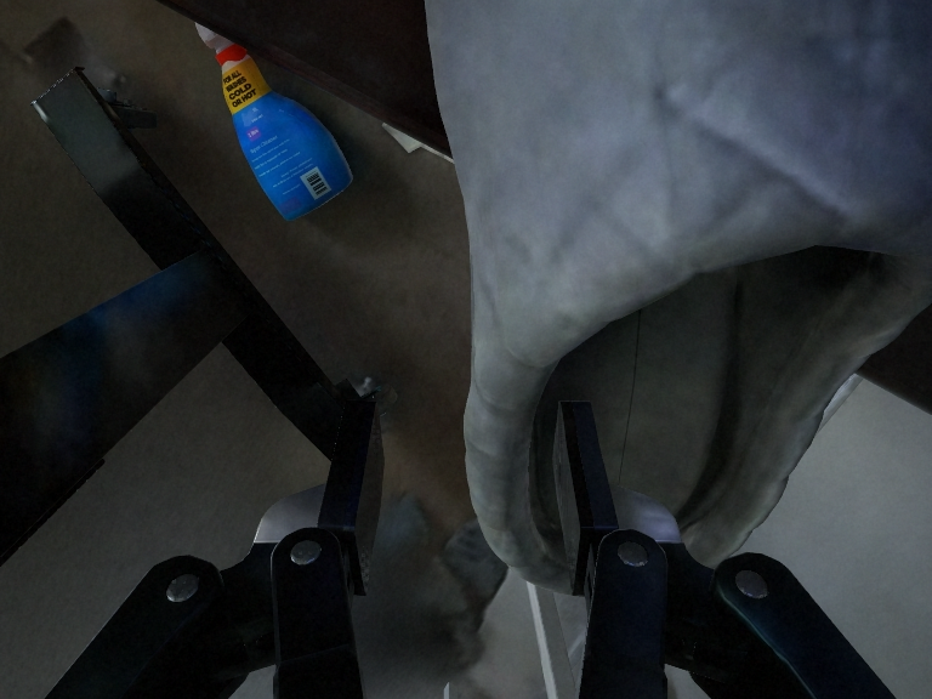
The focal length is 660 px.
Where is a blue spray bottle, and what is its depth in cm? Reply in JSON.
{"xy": [303, 149], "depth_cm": 85.6}
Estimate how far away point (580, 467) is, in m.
0.132
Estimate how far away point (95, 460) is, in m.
0.500
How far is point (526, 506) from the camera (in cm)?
18.0
